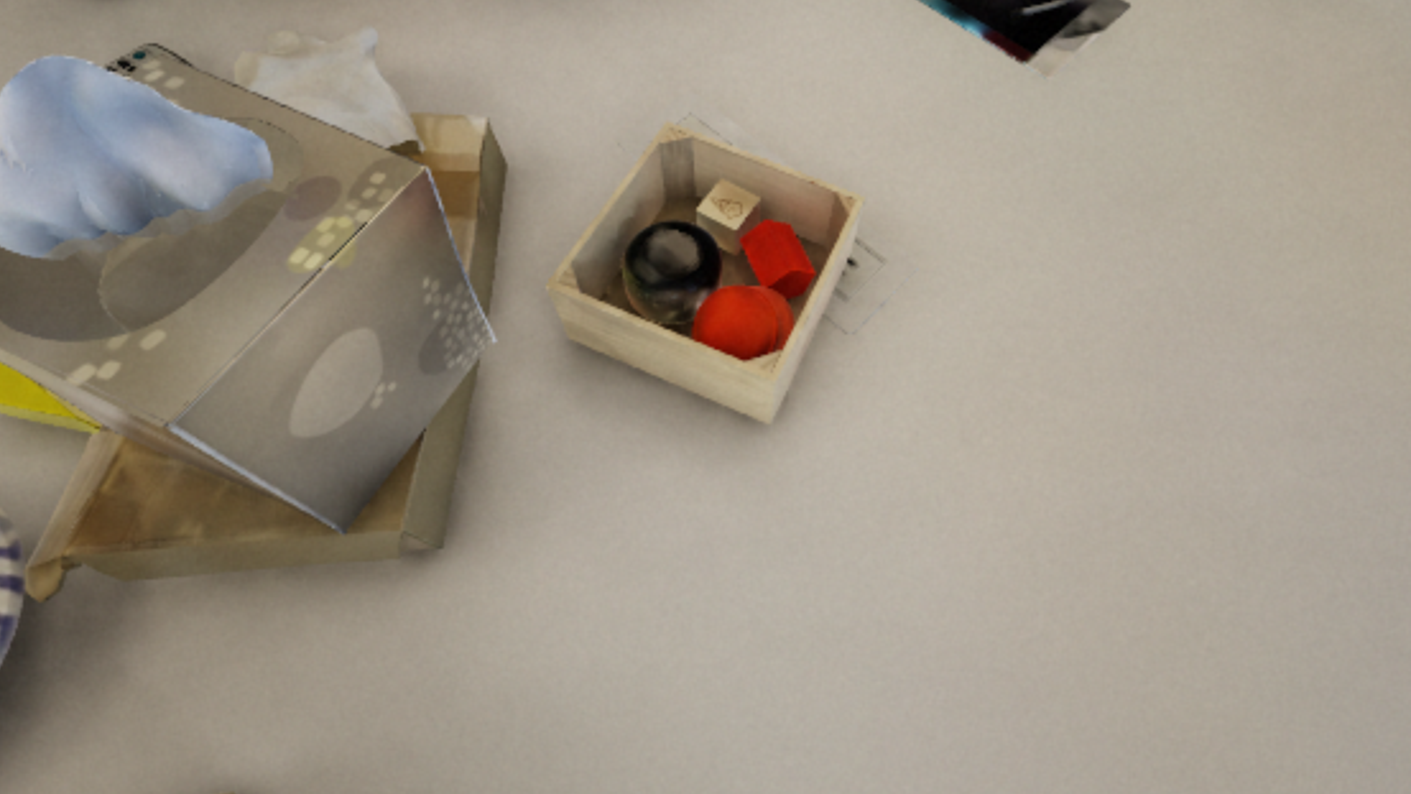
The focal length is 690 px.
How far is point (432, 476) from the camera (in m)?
0.334
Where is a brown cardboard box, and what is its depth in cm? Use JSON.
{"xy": [98, 527], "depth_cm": 27.9}
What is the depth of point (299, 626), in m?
0.324
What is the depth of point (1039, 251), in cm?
47.7
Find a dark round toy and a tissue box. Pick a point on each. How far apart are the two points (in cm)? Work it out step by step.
Dark round toy: at (664, 266), depth ~ 38.9 cm
Tissue box: at (90, 208), depth ~ 20.3 cm
Offset across the image ~ 13.1 cm
Depth offset = 38.9 - 20.3 = 18.6 cm
Distance = sqrt(offset across the image**2 + depth offset**2) = sqrt(13.1**2 + 18.6**2) = 22.8 cm
